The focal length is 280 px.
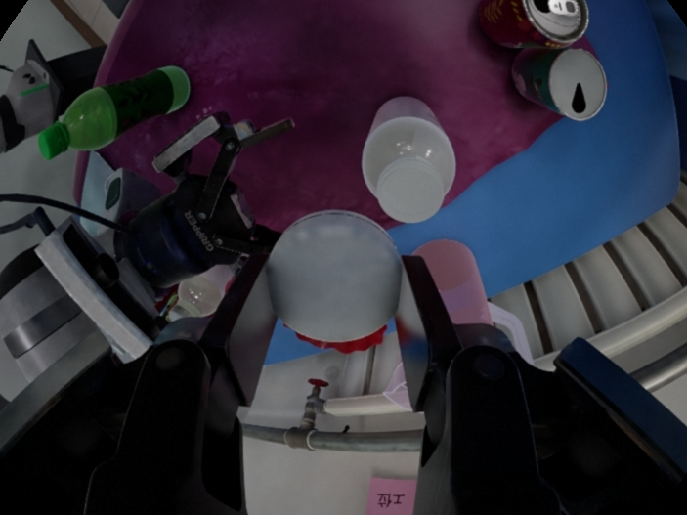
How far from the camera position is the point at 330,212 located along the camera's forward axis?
0.07m

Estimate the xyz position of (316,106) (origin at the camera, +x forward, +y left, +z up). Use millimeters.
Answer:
(282, 31, 170)

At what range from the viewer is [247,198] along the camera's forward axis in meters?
0.38

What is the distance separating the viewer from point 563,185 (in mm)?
274

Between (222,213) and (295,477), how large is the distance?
2.008 feet

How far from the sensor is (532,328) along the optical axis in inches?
13.87

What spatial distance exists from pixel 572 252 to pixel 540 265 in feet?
0.19

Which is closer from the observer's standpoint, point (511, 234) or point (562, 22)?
point (562, 22)

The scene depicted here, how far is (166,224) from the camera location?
0.585 feet

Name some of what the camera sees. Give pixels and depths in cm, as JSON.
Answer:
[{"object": "green drink bottle", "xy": [87, 116], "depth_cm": 15.5}, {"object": "green drink can", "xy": [566, 76], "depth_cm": 13.7}, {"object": "translucent white bottle", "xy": [417, 152], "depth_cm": 15.6}, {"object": "red drink can", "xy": [531, 10], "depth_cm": 10.1}]

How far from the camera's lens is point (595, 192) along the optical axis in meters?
0.26

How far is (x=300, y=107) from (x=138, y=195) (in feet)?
0.66

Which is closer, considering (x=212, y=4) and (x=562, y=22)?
(x=562, y=22)

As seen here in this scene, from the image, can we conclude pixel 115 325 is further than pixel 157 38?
No

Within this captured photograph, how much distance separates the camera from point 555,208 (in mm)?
298

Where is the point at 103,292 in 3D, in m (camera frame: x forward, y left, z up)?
(0.129, 0.151, -0.023)

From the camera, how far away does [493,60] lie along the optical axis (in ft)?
0.68

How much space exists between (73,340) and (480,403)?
10.26 inches
